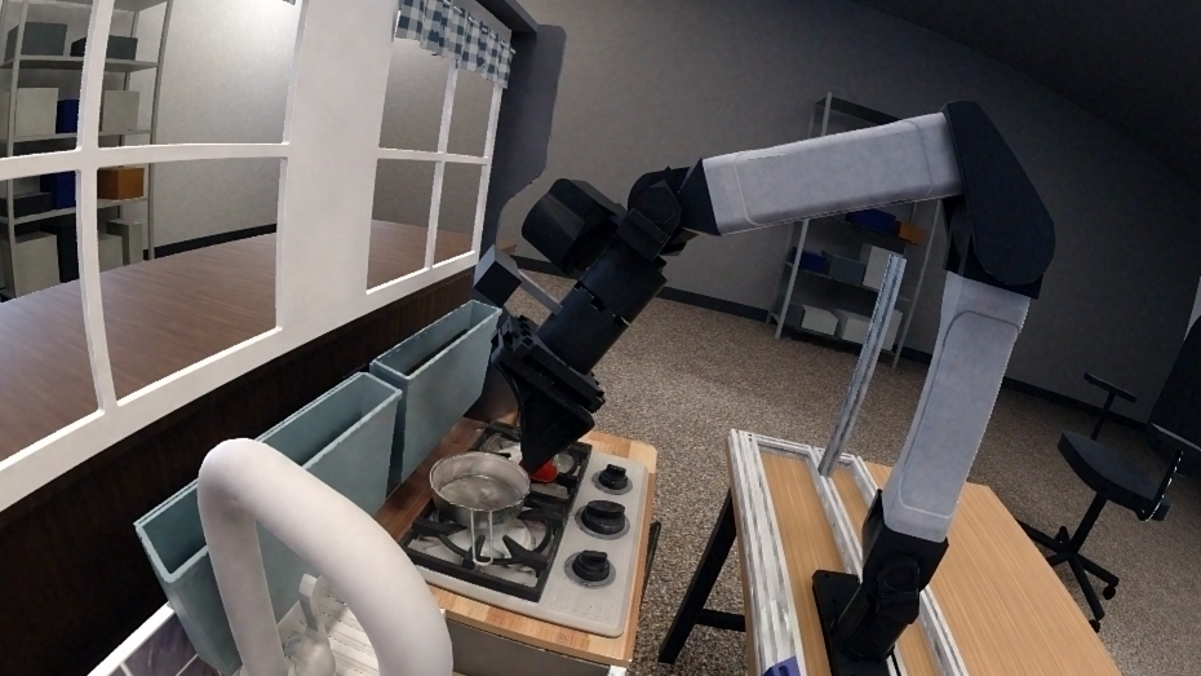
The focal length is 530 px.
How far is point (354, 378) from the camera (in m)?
0.414
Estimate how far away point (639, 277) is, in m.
0.398
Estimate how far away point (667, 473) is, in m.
1.653
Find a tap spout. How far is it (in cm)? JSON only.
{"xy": [404, 655], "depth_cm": 13.6}
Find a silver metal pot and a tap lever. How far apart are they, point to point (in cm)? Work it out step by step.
Silver metal pot: pixel (481, 485), depth ≈ 52.5 cm
Tap lever: pixel (310, 654), depth ≈ 27.1 cm
Offset in the image plane ≈ 10.0 cm
Depth offset = 52.5 - 27.1 = 25.4 cm
Distance = √(offset in the image plane² + depth offset²) = √(10.0² + 25.4²) = 27.3 cm
